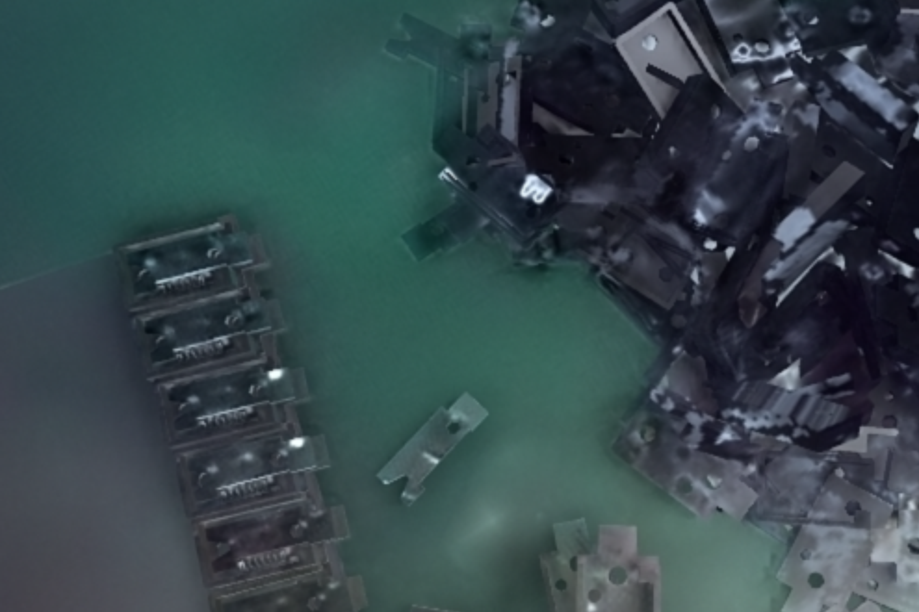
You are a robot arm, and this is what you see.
1. What's the depth of the housing located at (x=240, y=468) in this frame?
(1) 10 in
(2) 5 in
(3) 7 in
(4) 3 in
(1)
2. Depth estimate for the notched bar located at (x=422, y=442), please.
(1) 4 in
(2) 5 in
(3) 11 in
(4) 7 in
(3)
